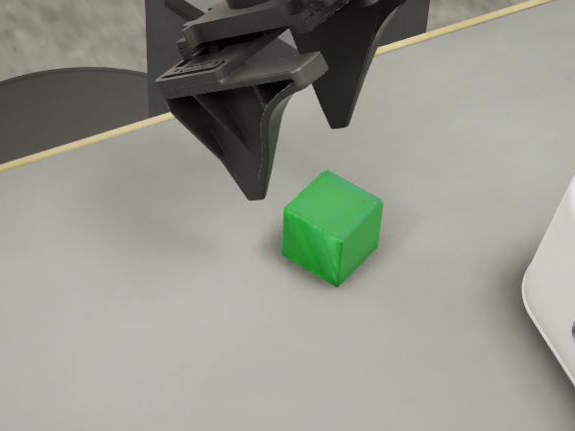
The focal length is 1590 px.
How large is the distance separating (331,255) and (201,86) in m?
0.128

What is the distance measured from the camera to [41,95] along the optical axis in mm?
1771

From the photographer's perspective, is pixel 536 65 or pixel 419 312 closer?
pixel 419 312

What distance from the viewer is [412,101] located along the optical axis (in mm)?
971

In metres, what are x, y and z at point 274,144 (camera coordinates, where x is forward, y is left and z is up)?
(0.805, 0.007, 0.036)

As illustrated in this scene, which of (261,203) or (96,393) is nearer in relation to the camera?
(96,393)

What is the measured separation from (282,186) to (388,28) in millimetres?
209

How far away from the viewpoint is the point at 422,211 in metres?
0.908

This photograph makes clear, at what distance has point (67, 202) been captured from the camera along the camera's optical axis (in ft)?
2.958

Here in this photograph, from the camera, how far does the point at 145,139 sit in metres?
0.939

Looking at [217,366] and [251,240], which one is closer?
[217,366]

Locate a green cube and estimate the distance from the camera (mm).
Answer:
[329, 205], 856 mm

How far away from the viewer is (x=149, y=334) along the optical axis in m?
0.838

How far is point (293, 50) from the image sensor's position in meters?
1.005

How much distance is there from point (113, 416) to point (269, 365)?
0.282 ft

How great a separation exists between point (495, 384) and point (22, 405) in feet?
0.800

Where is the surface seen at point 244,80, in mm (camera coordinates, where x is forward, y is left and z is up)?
(761, 21, 65)

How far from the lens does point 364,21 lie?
32.92 inches
